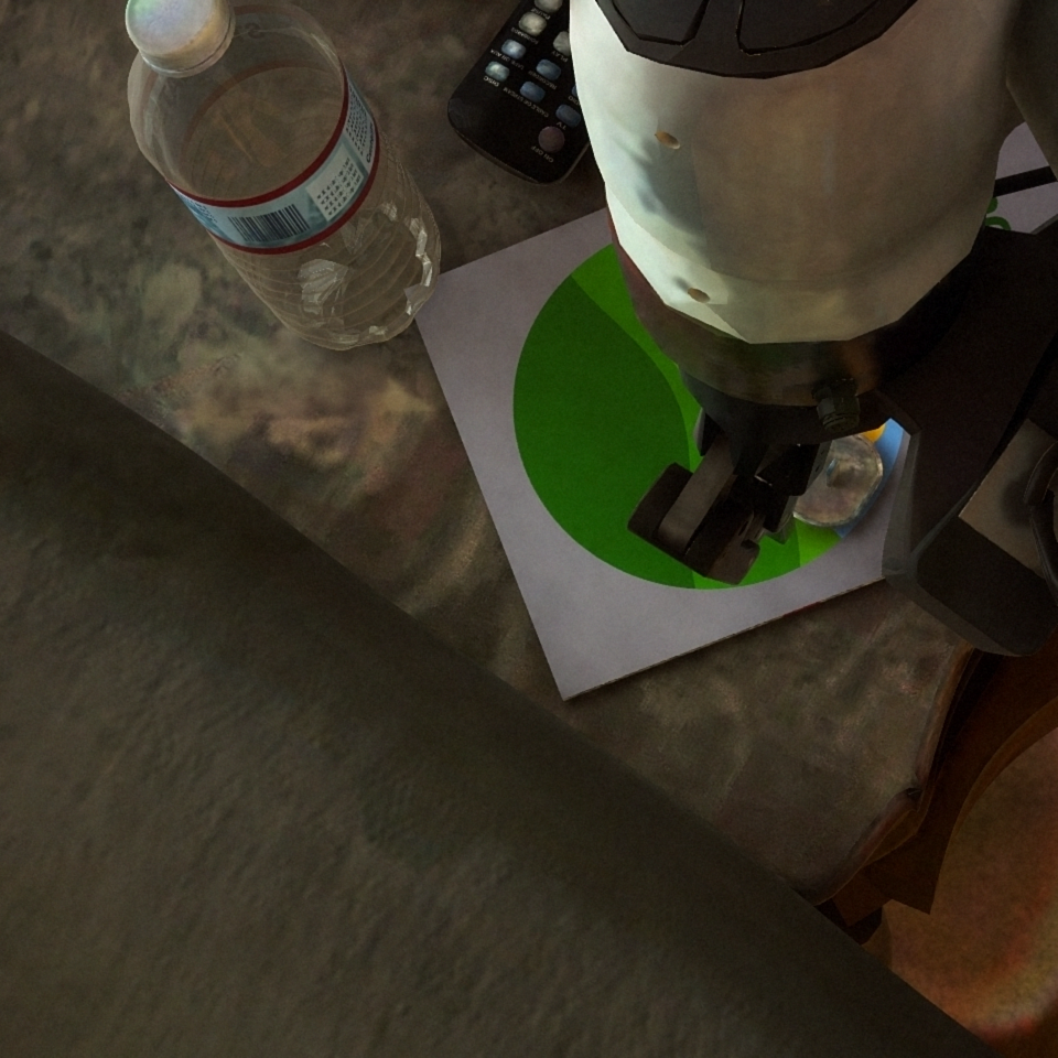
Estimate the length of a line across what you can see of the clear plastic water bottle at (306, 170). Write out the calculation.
Real span ~ 6.2 cm
Opposite edges: (205, 229), (381, 127)
Span in pixels = sqrt((381 - 205)**2 + (229 - 127)**2) = 203 px
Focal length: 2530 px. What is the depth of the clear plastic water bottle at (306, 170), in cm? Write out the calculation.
Depth = focal length * real span / span in pixels = 2530 * 6.2 / 203 = 77.3 cm
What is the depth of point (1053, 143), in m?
0.510
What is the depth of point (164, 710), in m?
0.696
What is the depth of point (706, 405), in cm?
66.8
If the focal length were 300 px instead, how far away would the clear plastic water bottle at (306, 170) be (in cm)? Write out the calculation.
Depth = focal length * real span / span in pixels = 300 * 6.2 / 203 = 9.2 cm
